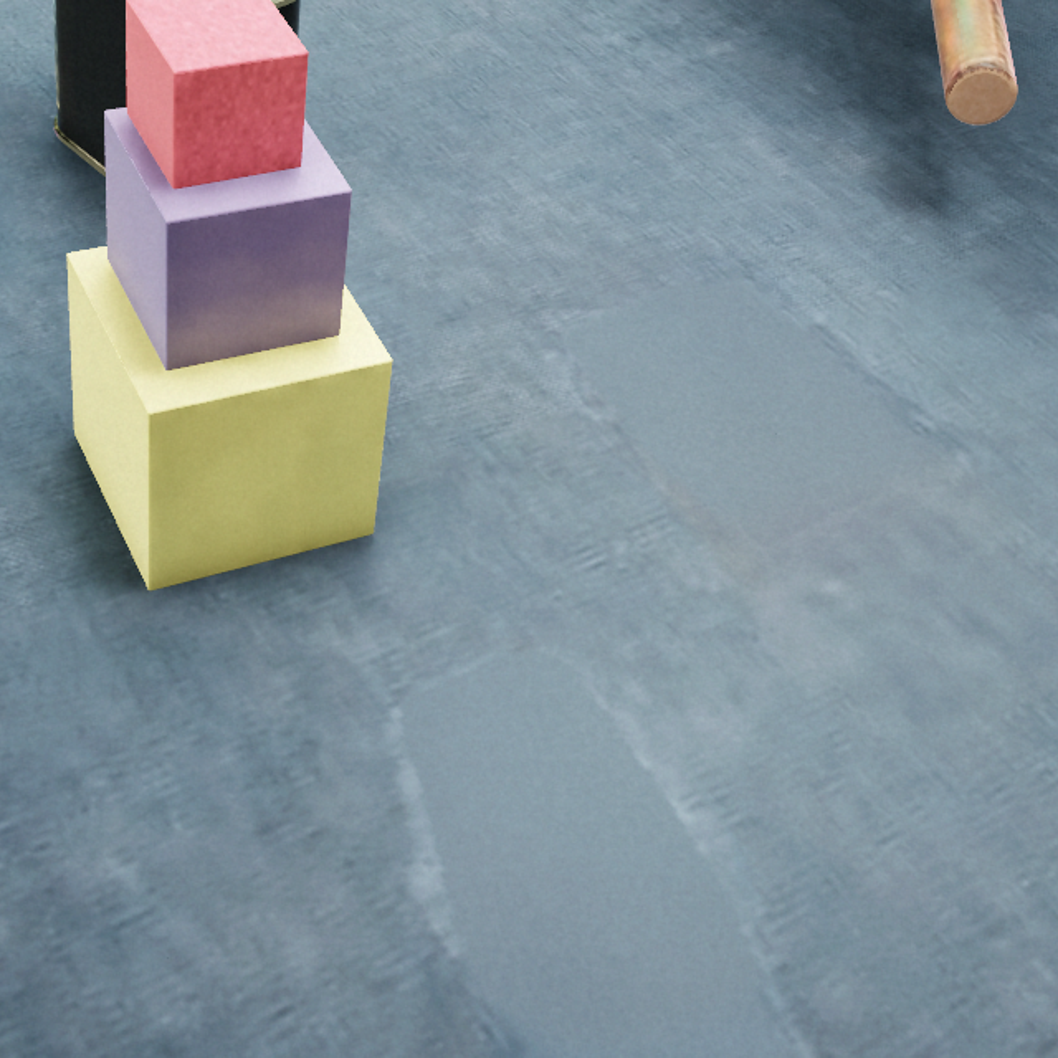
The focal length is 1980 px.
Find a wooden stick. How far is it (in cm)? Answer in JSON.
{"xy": [977, 76], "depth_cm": 71.5}
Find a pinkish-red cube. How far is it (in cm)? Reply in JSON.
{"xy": [204, 118], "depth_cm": 49.2}
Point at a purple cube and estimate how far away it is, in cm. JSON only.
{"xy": [161, 250], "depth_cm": 50.5}
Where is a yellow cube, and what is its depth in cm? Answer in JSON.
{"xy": [305, 433], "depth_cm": 55.2}
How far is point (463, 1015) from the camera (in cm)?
48.8
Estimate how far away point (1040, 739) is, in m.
0.582
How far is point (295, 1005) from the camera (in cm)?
48.3
